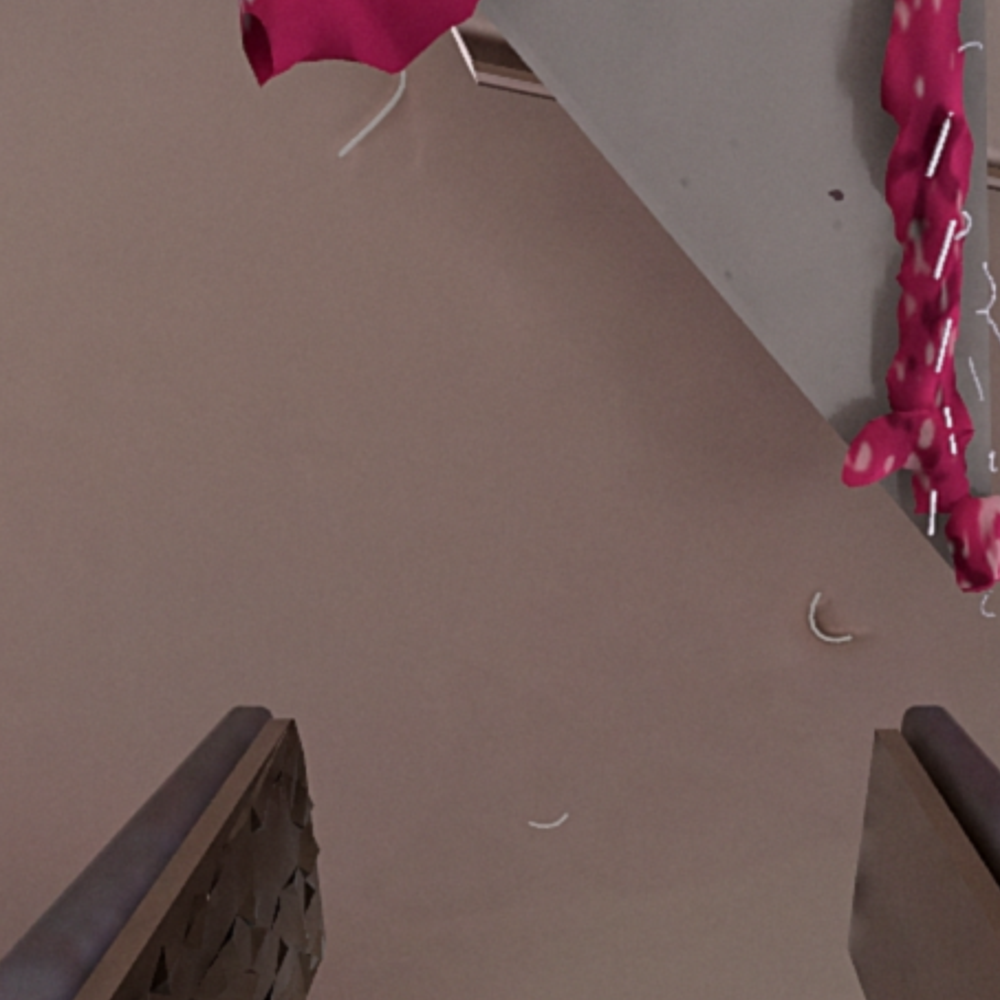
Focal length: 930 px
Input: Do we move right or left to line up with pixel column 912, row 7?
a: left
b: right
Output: b
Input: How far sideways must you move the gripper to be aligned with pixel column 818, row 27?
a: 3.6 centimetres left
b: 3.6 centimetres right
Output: b
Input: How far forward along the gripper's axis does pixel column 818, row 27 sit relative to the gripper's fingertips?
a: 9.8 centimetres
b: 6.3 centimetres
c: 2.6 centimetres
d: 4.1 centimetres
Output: a
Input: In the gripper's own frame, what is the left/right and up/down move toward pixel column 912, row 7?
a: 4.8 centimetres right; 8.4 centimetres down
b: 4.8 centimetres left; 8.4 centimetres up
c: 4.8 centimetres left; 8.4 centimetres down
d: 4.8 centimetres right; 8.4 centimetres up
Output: d
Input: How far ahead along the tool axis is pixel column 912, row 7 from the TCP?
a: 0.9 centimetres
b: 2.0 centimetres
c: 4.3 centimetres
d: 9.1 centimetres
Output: d
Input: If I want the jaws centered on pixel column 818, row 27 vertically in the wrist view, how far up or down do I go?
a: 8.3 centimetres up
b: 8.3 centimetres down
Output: a
